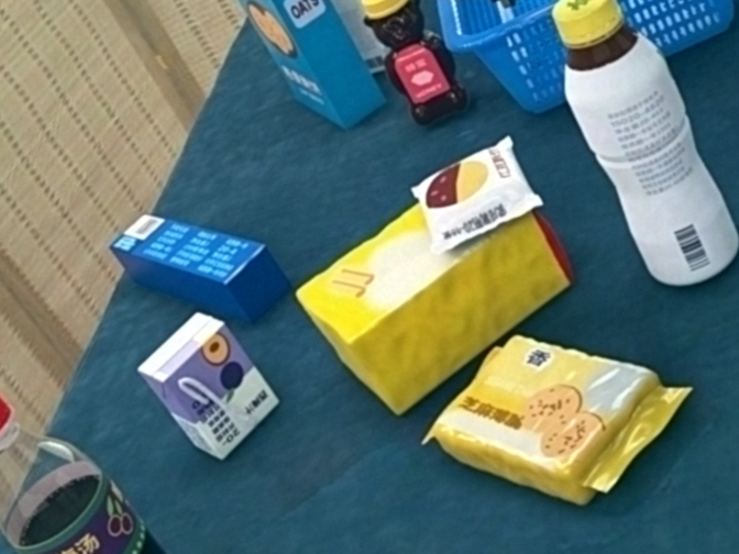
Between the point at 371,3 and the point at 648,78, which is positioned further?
the point at 371,3

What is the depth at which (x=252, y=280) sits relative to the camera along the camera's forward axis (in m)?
1.10

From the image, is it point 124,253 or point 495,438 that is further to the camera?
point 124,253

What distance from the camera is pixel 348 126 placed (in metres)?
1.31

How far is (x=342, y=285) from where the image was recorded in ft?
3.09

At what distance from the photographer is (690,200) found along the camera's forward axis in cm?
84.5

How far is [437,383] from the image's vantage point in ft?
3.04

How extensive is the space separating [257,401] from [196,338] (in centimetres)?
7.1

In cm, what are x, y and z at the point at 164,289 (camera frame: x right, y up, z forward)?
(-19.0, -1.1, 122.1)

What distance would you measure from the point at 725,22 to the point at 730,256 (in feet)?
1.04

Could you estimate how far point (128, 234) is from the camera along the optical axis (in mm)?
1249

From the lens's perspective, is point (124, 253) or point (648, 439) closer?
point (648, 439)

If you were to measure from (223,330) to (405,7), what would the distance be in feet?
1.24

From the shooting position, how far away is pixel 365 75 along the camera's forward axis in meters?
1.30

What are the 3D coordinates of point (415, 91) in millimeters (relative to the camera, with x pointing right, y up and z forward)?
(43, 173, 1215)

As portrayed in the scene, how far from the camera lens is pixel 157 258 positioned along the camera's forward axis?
1180mm

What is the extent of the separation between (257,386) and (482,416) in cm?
22.3
